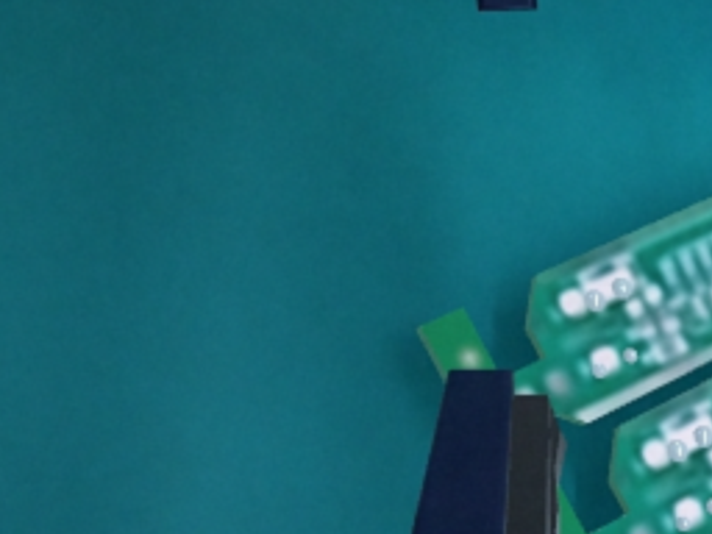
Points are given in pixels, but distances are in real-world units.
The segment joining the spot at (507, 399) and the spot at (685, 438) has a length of 3.1 inches.
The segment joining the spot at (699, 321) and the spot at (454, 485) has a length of 3.7 inches.
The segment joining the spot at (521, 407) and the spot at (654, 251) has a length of 3.3 inches.
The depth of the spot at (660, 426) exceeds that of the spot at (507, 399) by 2.9 inches.
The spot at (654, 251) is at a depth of 6.9 inches.
